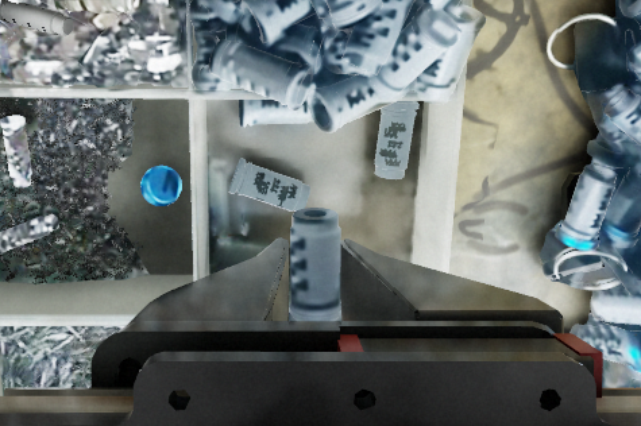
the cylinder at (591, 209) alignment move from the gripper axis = Right: 10.9 cm, up: 1.4 cm
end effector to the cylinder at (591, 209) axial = 7.2 cm
